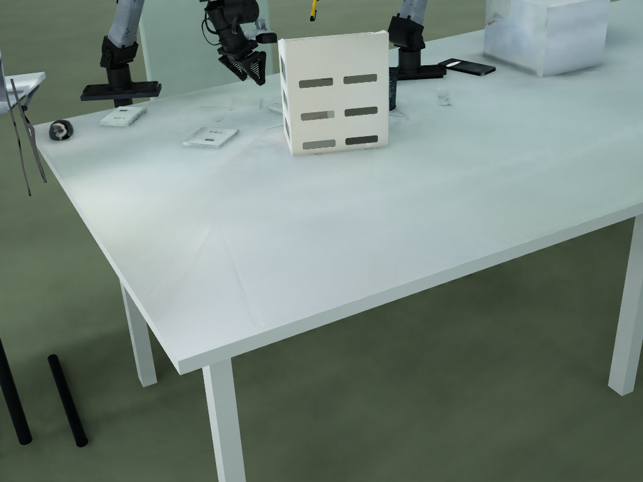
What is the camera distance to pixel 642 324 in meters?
2.006

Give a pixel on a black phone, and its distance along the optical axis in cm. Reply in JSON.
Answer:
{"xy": [453, 62], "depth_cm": 230.3}

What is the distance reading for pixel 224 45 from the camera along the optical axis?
1.870m

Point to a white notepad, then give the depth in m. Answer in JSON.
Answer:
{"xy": [220, 138], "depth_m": 1.854}

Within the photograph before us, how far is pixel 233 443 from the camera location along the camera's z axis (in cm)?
148.5

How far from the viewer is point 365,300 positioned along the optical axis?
125.6cm

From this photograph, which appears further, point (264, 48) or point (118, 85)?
point (264, 48)

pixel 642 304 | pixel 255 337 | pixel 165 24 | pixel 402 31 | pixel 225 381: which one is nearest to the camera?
pixel 255 337

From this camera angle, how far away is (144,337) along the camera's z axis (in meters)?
2.154

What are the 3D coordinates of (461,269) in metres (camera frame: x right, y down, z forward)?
(0.233, 0.048, 1.333)

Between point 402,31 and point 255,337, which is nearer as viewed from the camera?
point 255,337

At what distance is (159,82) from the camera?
266.3 cm

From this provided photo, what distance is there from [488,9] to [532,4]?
192mm

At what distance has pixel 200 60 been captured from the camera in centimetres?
269.7

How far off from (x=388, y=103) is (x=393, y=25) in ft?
1.640

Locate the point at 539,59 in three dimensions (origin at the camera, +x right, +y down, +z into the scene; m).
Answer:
(0.592, -0.492, 2.168)

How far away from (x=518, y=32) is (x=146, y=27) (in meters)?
1.168

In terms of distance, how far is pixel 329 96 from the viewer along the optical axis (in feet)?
5.633

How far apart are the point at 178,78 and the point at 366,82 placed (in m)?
1.150

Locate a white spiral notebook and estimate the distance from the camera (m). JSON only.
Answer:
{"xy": [125, 113], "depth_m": 2.030}

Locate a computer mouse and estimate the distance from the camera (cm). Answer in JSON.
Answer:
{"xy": [65, 132], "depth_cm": 191.0}
